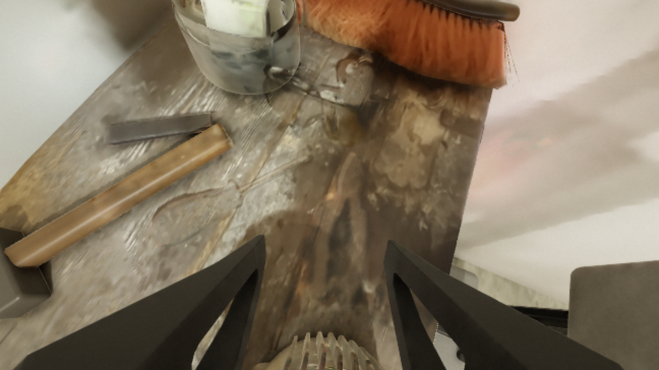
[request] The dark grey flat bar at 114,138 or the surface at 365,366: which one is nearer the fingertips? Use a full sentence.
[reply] From the fingertips, the nearer of the dark grey flat bar at 114,138 and the surface at 365,366 is the surface at 365,366.
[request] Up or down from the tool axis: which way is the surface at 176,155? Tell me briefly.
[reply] It's down.
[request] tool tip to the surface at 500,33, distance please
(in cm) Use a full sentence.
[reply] The surface at 500,33 is located 40.1 cm from the end effector's fingertips.
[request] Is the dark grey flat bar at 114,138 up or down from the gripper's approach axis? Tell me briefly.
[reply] Go down.
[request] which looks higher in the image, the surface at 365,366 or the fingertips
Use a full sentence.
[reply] The fingertips are higher in the image.
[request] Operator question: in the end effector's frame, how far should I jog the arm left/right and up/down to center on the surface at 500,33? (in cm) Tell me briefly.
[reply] Move the gripper 23.8 cm right and 10.9 cm up.
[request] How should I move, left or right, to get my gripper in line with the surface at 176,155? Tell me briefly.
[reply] The surface at 176,155 is positioned to the gripper's left.
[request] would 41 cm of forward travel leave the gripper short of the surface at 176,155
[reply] no
